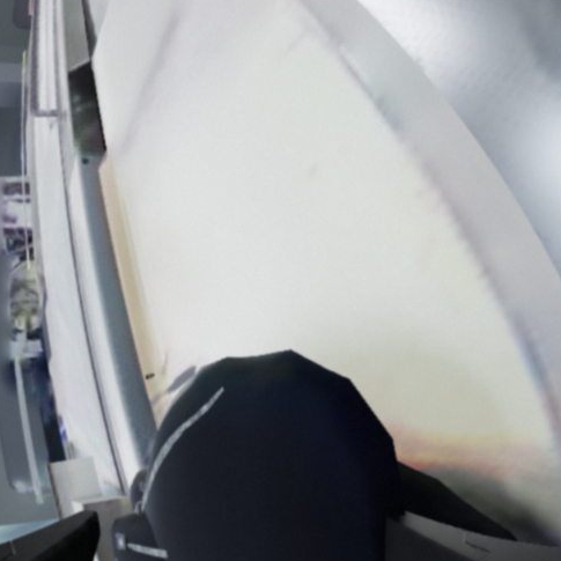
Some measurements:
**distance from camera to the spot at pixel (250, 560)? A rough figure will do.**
6 in

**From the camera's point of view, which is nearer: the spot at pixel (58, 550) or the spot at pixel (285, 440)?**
The spot at pixel (58, 550)

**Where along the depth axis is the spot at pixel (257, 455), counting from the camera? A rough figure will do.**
6 in

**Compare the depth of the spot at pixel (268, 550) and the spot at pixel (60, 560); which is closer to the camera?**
The spot at pixel (60, 560)

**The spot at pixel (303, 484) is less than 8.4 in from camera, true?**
Yep

